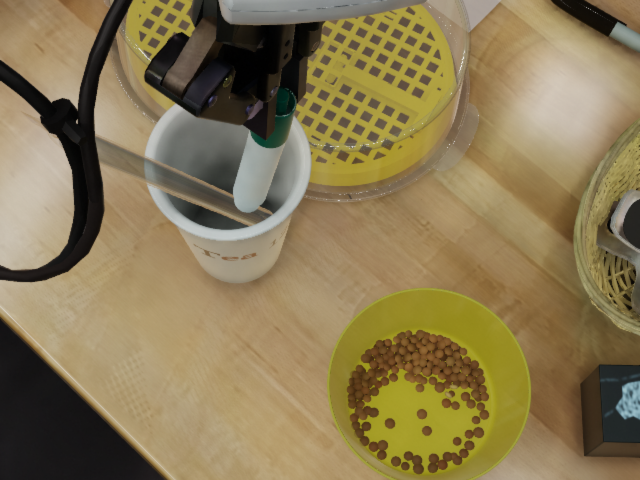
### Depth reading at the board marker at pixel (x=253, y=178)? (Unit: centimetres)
approximately 61.5 cm

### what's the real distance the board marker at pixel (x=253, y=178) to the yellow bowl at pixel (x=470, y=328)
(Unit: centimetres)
approximately 21.1 cm

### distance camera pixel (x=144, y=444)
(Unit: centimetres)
approximately 75.3 cm

